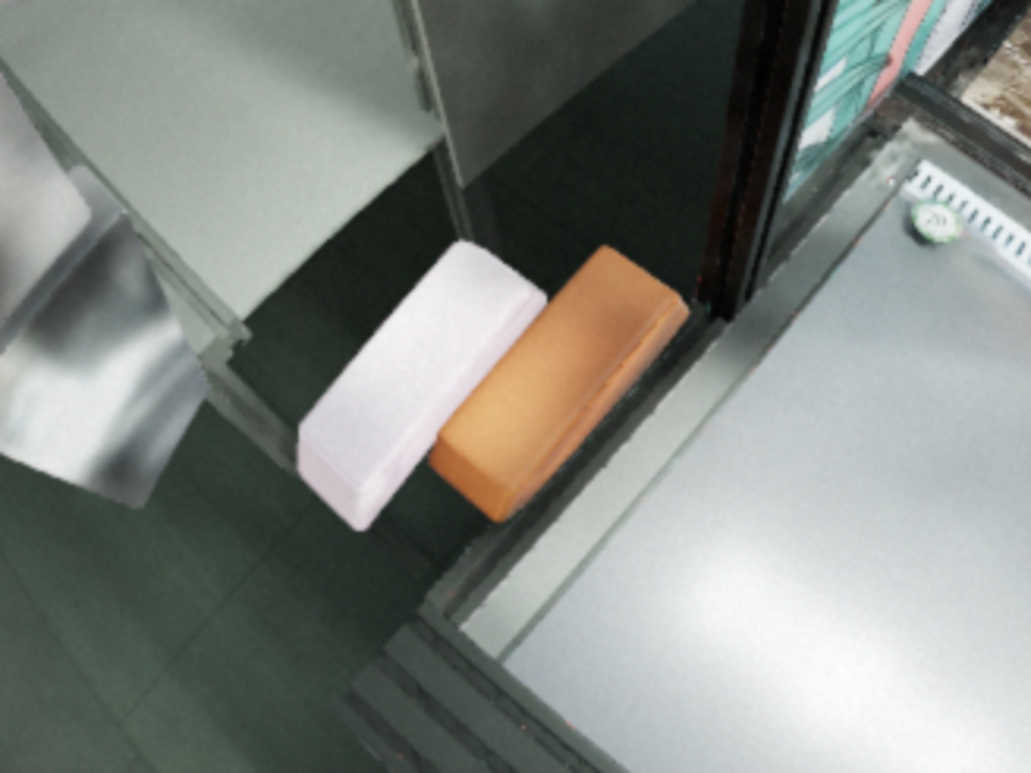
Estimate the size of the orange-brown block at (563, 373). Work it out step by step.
Physical size ≈ 16.6 cm
Edge pixels: (459, 491), (650, 276)
Size in the image = √((650 - 459)² + (491 - 276)²) = 288 px
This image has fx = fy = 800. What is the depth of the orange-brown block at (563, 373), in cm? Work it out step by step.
Distance = focal length × physical size / size in the image = 800 × 16.6 / 288 = 46.1 cm
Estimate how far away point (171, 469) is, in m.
1.259
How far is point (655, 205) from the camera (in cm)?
147.4
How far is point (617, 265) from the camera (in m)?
0.467
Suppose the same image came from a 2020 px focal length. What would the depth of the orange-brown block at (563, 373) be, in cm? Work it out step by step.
Distance = focal length × physical size / size in the image = 2020 × 16.6 / 288 = 116.4 cm
